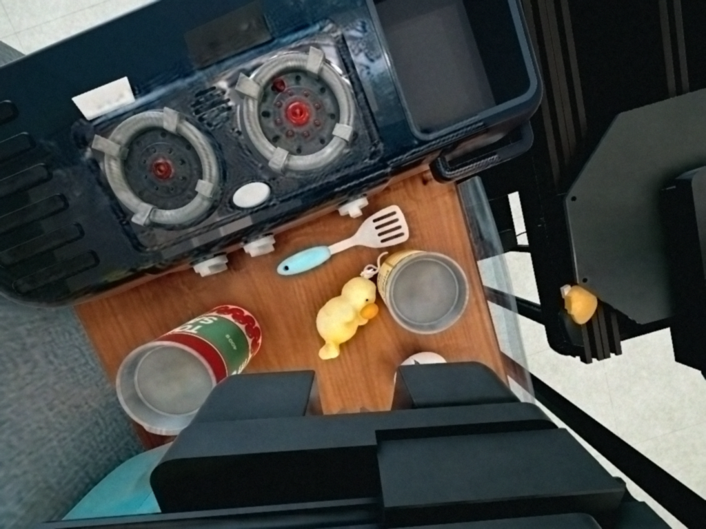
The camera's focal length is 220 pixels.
the yellow duck doll at 336,317 camera depth (metres): 0.19
the pineapple can at 438,288 camera depth (metres): 0.18
the spot at pixel 656,96 camera depth (metres): 0.22
the spot at pixel 188,24 camera depth (metres): 0.16
the spot at pixel 455,193 camera depth (metres): 0.22
